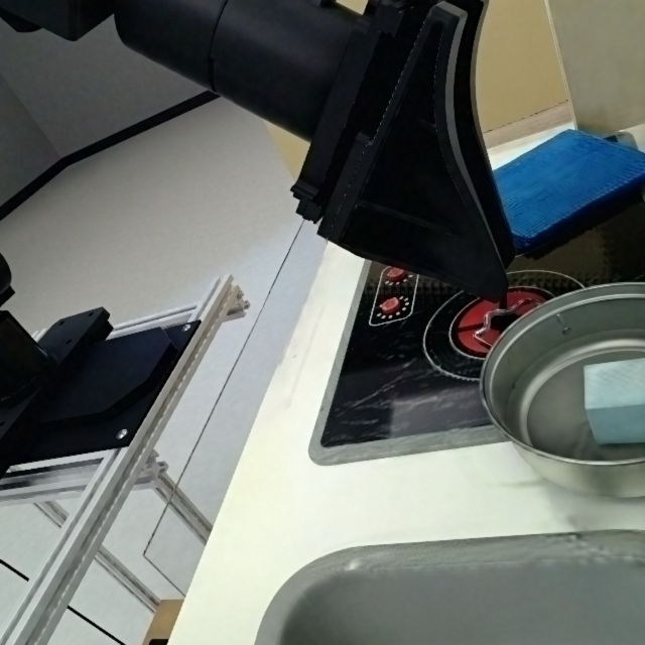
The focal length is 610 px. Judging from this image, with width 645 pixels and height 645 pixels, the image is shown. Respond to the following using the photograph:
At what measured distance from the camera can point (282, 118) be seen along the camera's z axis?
0.857 feet

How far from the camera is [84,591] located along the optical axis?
1336 mm

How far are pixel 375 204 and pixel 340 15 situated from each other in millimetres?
76

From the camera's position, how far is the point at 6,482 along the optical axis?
0.514m

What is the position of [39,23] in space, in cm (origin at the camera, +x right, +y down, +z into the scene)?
(-11.9, -12.6, 25.7)

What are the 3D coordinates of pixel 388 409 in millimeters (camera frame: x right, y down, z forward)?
(35, 46, 320)

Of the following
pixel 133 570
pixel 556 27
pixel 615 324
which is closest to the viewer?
pixel 615 324

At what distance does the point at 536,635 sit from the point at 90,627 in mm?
1250

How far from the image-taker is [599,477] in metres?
0.217

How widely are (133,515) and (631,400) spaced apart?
1430mm

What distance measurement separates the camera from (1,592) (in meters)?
1.458

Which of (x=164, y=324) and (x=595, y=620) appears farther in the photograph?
(x=164, y=324)

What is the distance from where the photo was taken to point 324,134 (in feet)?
0.799

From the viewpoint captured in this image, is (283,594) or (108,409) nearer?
(283,594)

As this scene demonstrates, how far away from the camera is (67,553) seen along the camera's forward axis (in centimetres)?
36.3

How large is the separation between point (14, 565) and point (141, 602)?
25.01 inches

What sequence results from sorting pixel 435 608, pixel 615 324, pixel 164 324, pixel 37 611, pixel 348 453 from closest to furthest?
pixel 435 608, pixel 615 324, pixel 348 453, pixel 37 611, pixel 164 324

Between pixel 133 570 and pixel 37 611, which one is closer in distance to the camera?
pixel 37 611

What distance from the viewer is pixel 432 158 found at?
247 millimetres

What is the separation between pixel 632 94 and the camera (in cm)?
43.6

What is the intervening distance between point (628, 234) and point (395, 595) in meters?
0.237

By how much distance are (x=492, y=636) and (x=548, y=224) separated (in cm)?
23.6

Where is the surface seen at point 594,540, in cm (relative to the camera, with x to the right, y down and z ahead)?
(9.7, 7.8, 21.7)
